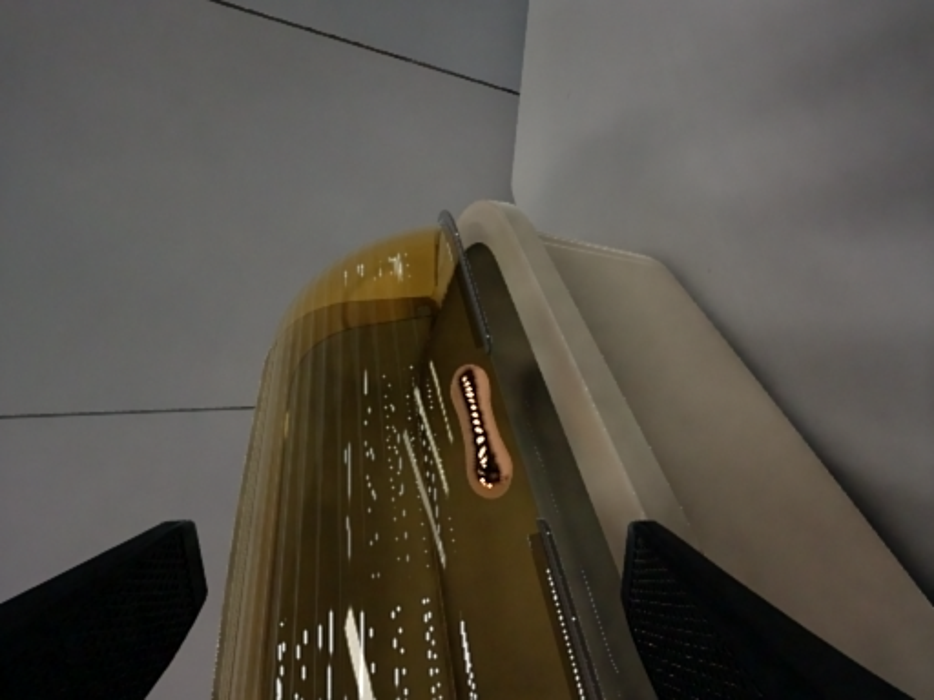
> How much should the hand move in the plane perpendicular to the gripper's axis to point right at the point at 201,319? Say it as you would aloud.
two hundred seventy-one millimetres left and twelve millimetres up
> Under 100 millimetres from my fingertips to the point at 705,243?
nope
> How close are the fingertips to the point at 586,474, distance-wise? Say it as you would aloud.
seventy millimetres
